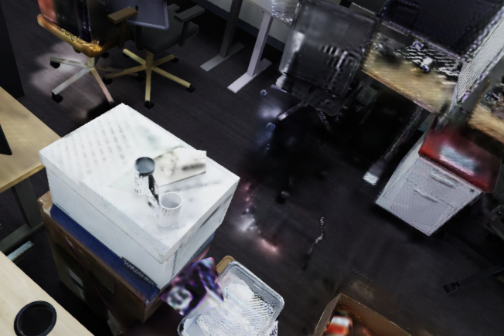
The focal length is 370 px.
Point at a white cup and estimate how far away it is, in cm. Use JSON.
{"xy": [141, 175], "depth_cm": 94.8}
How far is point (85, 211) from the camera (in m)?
1.109
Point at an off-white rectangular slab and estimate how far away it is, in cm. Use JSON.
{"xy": [178, 161], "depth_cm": 111.0}
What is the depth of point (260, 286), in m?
1.353
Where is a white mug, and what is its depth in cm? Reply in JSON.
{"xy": [166, 215], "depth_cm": 92.1}
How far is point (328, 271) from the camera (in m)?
2.095
